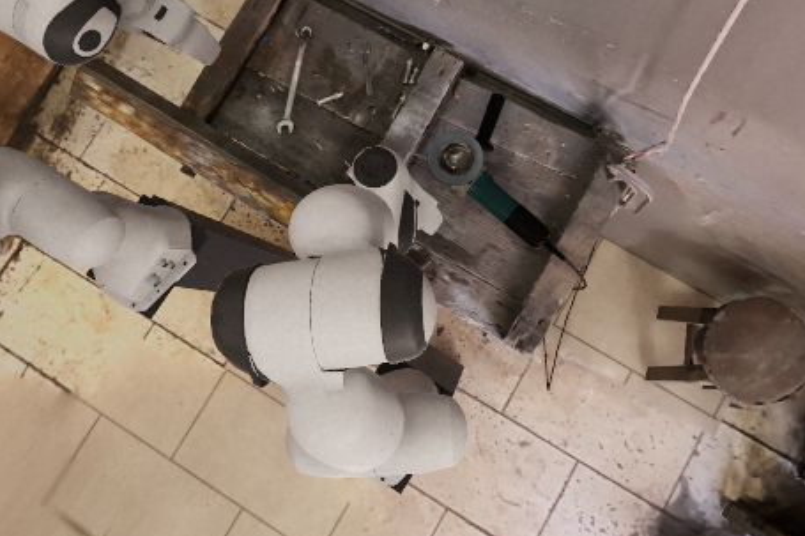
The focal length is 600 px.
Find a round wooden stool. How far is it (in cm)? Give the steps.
Pixel: (774, 349)
Endpoints: (724, 394), (743, 299)
Size in pixels = √((743 − 724)² + (394 − 299)²) = 97 px
Actual size ≈ 23.8 cm
Depth = focal length × actual size / size in pixels = 600 × 23.8 / 97 = 147.2 cm
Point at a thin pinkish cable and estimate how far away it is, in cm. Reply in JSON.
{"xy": [657, 149], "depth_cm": 100.3}
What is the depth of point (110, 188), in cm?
219.3
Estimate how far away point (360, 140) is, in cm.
126.8
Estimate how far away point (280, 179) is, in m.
1.220
